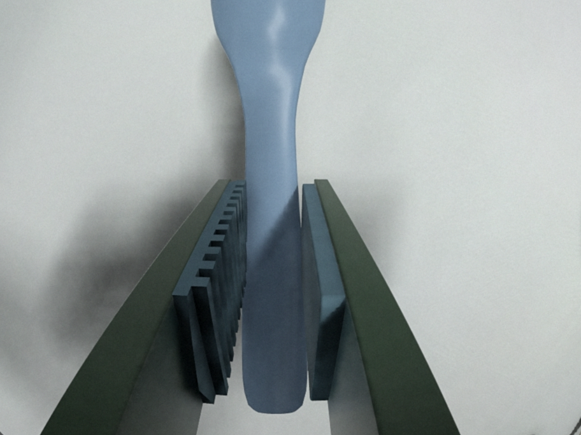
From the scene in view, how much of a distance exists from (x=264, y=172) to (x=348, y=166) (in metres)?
0.083

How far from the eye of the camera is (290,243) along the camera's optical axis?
0.079 m

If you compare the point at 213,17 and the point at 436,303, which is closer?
the point at 213,17

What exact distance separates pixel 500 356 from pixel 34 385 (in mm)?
355

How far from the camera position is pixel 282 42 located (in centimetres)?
7.4

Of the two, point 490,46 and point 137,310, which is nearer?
point 137,310

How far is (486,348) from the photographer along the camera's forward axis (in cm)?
17.0

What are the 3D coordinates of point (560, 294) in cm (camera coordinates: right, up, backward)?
(20.2, -5.6, -16.9)

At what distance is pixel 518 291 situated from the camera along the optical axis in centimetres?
16.6

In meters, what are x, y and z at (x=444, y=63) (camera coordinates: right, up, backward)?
(0.089, 0.088, -0.150)

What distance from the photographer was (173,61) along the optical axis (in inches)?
5.74

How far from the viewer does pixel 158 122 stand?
0.149 m

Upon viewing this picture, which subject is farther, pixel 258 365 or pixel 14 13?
pixel 14 13

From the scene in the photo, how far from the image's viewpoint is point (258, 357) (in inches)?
2.98

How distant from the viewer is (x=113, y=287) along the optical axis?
0.158 m

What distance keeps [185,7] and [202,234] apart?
6.26 inches

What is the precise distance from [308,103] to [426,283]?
0.383ft

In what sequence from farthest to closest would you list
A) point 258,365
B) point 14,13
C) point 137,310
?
point 14,13 → point 258,365 → point 137,310

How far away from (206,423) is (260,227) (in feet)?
0.545

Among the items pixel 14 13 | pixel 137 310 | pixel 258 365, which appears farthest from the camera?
pixel 14 13

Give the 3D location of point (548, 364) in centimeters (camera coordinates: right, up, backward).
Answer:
(21.2, -11.8, -17.5)

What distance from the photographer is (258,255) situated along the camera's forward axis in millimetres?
79

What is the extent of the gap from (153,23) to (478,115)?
0.633 feet
